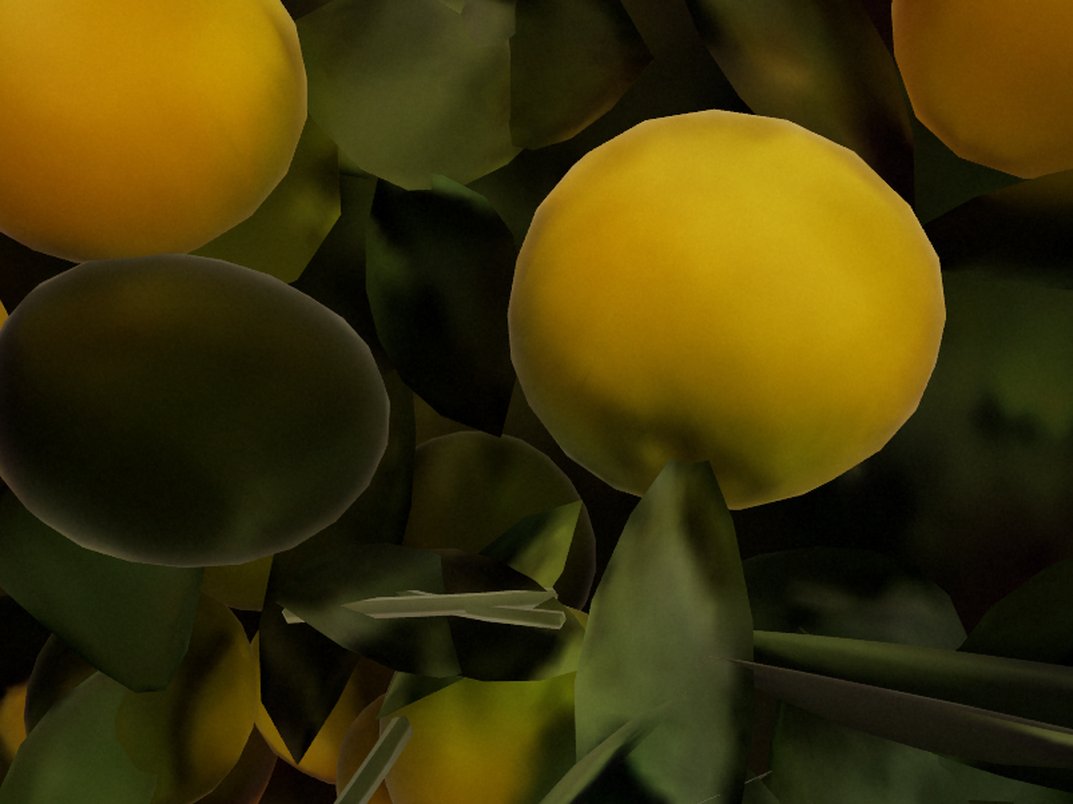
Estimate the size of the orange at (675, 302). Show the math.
True span ≈ 5.6 cm
Edge pixels: (513, 279), (940, 340)
Span in pixels = sqrt((940 - 513)^2 + (340 - 279)^2) = 431 px
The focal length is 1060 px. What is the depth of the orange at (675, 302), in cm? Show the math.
Depth = focal length * true span / span in pixels = 1060 * 5.6 / 431 = 13.8 cm
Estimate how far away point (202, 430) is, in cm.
13.6
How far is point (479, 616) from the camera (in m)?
0.14
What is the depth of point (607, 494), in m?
0.29
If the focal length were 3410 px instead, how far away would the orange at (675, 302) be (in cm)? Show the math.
Depth = focal length * true span / span in pixels = 3410 * 5.6 / 431 = 44.3 cm
